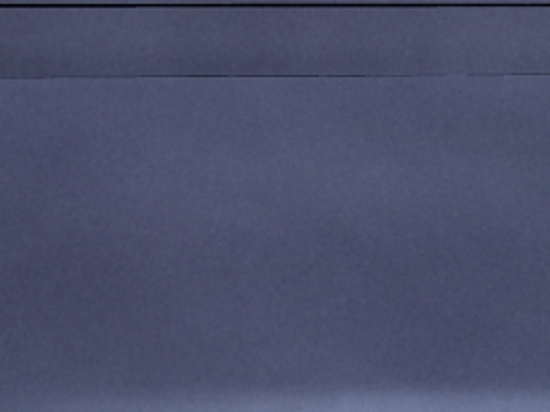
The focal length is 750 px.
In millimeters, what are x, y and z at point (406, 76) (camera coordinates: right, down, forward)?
(65, -65, 389)

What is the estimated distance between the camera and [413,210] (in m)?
0.315

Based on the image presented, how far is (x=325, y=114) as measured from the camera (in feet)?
1.180

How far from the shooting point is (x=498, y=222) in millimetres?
314

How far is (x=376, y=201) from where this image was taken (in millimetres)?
317

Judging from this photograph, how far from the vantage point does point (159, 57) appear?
36.6 cm

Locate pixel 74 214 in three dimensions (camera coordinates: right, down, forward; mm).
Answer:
(-82, 3, 296)

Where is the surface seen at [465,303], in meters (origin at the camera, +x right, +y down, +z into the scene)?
(0.068, 0.036, 0.280)

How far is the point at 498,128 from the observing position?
0.361m

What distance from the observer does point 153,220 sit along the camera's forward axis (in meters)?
0.297

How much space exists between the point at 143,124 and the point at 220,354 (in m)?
0.134

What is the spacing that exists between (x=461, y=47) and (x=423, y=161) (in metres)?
0.077

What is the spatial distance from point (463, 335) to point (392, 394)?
0.038 meters

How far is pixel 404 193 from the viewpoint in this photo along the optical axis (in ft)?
1.057

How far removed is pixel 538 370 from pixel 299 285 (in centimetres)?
8.6

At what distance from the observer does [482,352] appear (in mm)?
264

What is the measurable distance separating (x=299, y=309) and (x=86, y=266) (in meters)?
0.081

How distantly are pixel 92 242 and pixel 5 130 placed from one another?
3.36 inches
